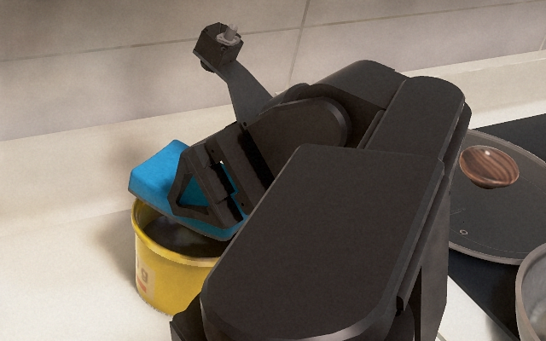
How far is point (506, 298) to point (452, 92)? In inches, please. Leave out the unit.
13.8
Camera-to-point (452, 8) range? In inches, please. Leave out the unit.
42.7
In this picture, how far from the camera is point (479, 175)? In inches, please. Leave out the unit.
38.7
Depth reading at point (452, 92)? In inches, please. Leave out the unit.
23.9
